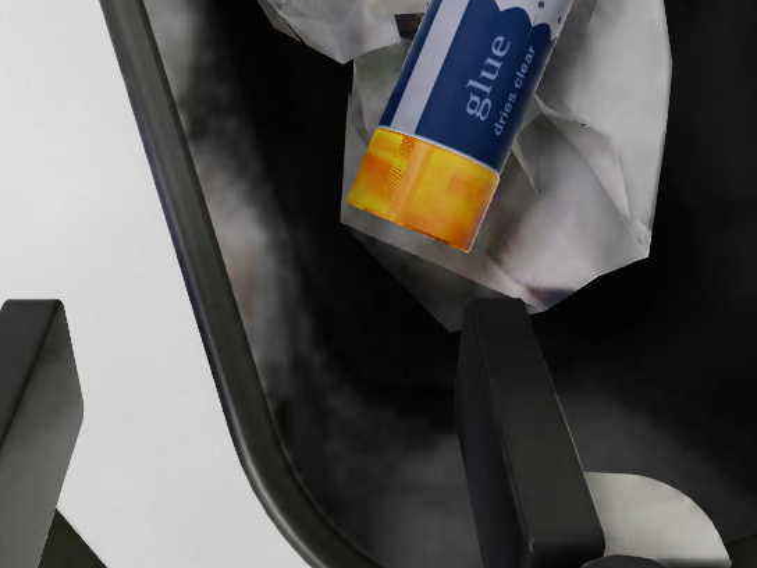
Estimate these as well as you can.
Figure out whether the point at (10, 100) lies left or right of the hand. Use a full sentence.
In this image, the point at (10, 100) sits on the gripper's left.

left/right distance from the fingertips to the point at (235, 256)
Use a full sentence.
The horizontal offset in the image from the tool tip to the point at (235, 256) is 5mm to the left.

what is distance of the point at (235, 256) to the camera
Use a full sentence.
Measured from the camera, the point at (235, 256) is 118mm away.

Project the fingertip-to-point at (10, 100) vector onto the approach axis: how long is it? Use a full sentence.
The approach depth from the fingertips to the point at (10, 100) is about 169mm.

